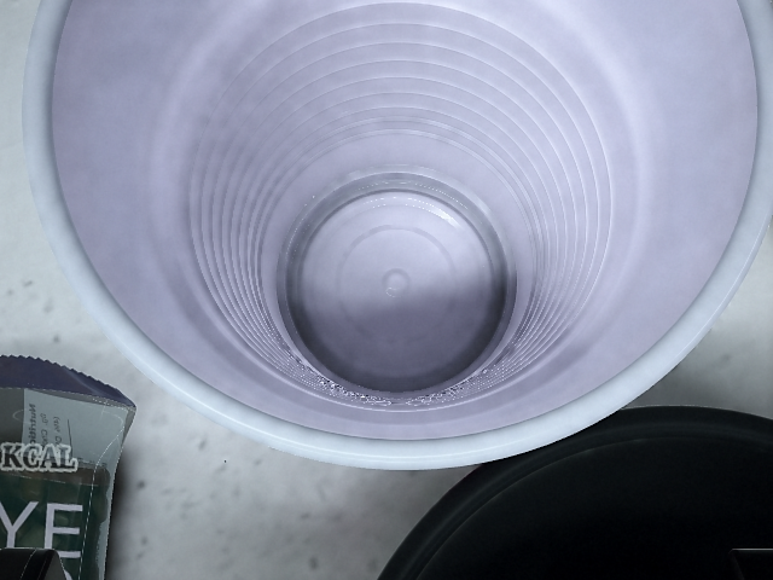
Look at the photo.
Q: L/R offset to point (701, 538) from the tips, in inches? A rough figure will do.
A: right: 3in
Q: How far does the hand have to reach forward to get level with point (109, 158), in inches? A rough figure will do.
A: 1in
Q: Should the end effector go left or right so it's aligned with point (591, 219)?
A: right
Q: can u tell if point (109, 158) is left or right of gripper
A: left
Q: Given the gripper's current pointing direction, how far ahead of the fingertips is point (591, 219), in inches? A rough figure will do.
A: 2in
